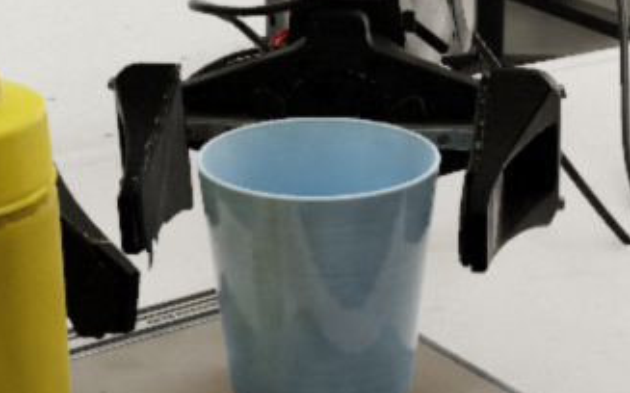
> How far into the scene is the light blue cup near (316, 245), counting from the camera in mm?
481
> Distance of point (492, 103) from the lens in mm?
532
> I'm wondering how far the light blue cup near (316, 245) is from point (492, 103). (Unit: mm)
88
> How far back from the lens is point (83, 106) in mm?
954
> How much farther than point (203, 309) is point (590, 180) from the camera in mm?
190
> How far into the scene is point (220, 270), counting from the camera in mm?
505
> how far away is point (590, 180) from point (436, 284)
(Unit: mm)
151
